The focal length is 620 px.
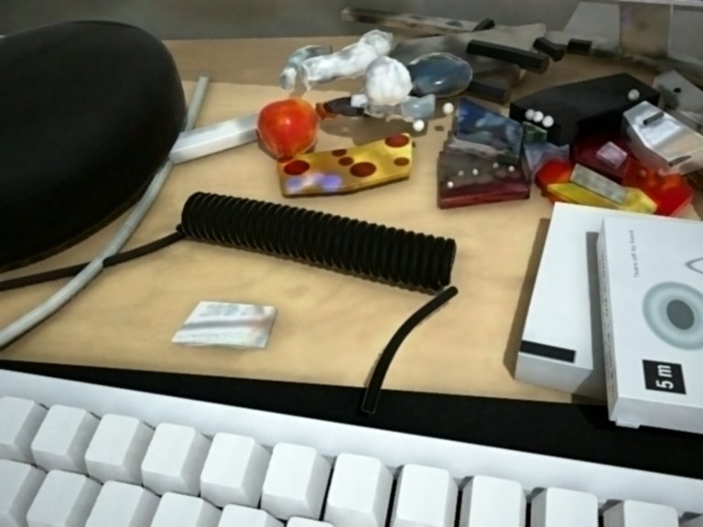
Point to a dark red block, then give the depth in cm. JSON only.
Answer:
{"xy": [478, 166], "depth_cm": 33.8}

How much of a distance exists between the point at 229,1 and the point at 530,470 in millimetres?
558

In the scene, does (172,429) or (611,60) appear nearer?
(172,429)

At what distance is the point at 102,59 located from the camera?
1.187 ft

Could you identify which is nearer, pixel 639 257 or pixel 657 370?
pixel 657 370

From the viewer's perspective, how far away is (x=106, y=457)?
0.19m

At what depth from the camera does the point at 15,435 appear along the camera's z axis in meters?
0.19

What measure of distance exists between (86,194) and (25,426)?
0.15 m

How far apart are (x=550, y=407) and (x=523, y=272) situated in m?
0.08

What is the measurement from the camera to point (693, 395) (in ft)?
0.64

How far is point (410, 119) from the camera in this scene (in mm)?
356

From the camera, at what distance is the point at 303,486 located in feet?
0.56

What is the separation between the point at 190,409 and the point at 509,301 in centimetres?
14.5

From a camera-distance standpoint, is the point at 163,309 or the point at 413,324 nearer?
the point at 413,324

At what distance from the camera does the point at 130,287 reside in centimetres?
30.2

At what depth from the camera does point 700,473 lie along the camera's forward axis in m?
0.21

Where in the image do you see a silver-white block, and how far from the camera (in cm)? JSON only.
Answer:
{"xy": [668, 147], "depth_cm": 31.3}

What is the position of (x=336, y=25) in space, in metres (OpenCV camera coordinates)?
(-0.015, -0.233, 0.606)

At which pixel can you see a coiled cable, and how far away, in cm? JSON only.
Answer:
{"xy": [405, 263], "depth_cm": 27.2}

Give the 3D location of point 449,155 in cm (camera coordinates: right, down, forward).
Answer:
(5.5, -6.1, 34.9)
